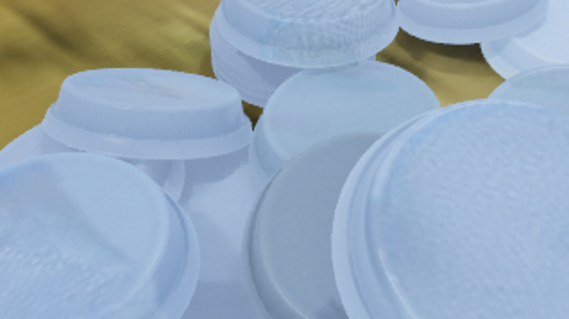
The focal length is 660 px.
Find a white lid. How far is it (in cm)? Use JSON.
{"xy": [190, 119], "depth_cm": 24.4}
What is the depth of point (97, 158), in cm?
21.3
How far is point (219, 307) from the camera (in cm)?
22.9
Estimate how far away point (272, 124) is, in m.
0.254
